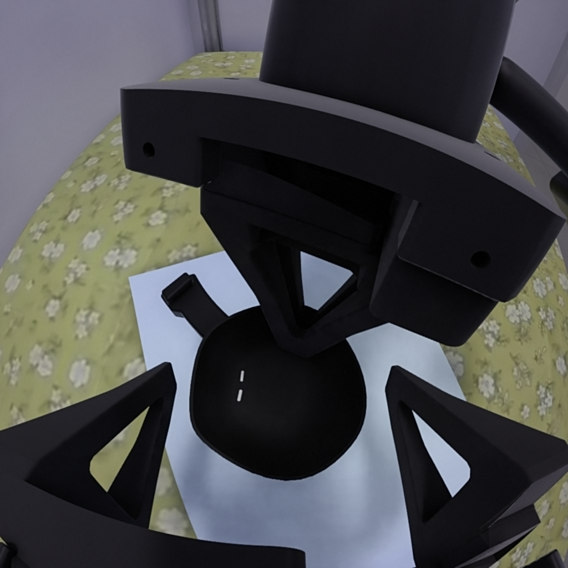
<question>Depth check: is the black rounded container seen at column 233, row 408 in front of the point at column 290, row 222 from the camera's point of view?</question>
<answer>No</answer>
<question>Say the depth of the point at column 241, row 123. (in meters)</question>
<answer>The depth is 0.029 m.</answer>
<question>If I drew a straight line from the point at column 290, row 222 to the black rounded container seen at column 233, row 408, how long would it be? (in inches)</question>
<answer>It's about 3.5 in.</answer>
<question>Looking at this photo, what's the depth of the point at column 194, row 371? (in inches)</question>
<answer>Around 4.3 in.</answer>
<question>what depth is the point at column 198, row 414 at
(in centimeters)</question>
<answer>Roughly 10.4 cm.</answer>
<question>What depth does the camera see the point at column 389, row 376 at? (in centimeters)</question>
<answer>The point at column 389, row 376 sits about 10.9 cm away.</answer>
